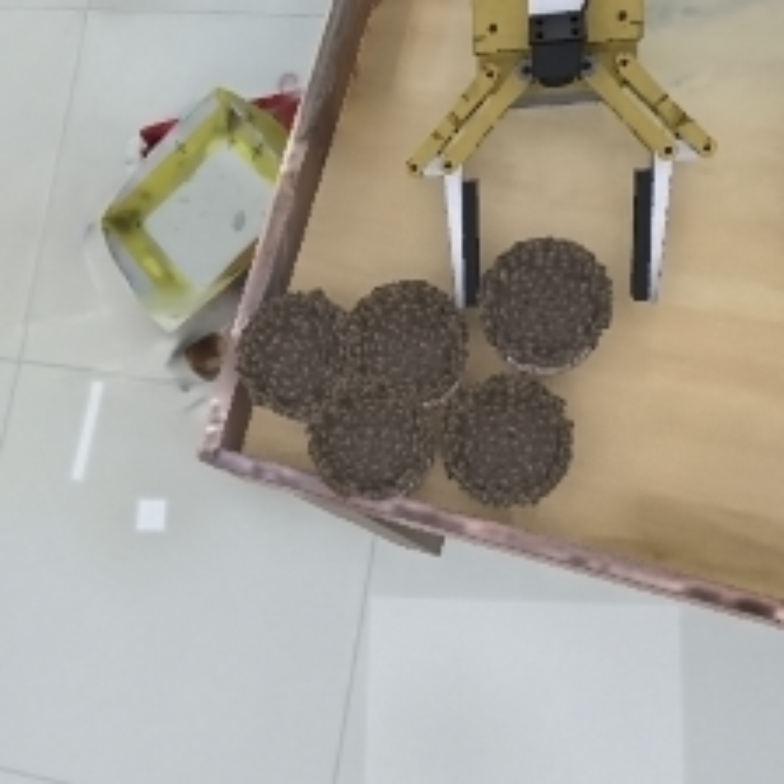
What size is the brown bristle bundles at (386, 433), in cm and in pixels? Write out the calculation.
Actual span ≈ 7.2 cm
Endpoints: (308, 447), (433, 426)
Span in pixels = √((433 - 308)² + (447 - 426)²) = 127 px
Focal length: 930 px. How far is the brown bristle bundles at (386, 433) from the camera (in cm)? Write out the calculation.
Depth = focal length × actual span / span in pixels = 930 × 7.2 / 127 = 52.7 cm
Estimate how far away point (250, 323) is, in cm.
54.0
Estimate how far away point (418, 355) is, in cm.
51.7
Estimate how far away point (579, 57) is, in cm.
43.2
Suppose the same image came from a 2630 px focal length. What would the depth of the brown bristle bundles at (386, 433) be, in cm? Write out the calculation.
Depth = focal length × actual span / span in pixels = 2630 × 7.2 / 127 = 149.1 cm
